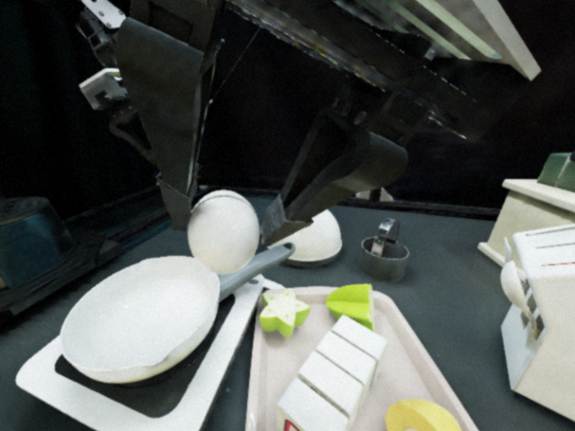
Of the white sushi slice located at (355,361) and the star fruit located at (288,308), which one is farther from the camera? Use a full sentence.
Answer:
When the star fruit located at (288,308) and the white sushi slice located at (355,361) are compared by camera distance, the farther is the star fruit.
I wonder if point (529,152) is further away from the camera than point (226,290). Reply YES or NO.
Answer:
YES
Compute the depth of the white sushi roll located at (352,332) in camera coordinates. Use a full sentence.
Answer:
As far as I can tell, the white sushi roll located at (352,332) is 7.6 inches from the camera.
Which of the white frying pan located at (141,339) and point (458,195) is the camera farther from? Use a full sentence.
Answer:
Between point (458,195) and the white frying pan located at (141,339), the one that lies farther from the camera is point (458,195).
What is the depth value of point (285,19)? Tell me briefly.
Answer:
Point (285,19) is at a depth of 2.4 inches.
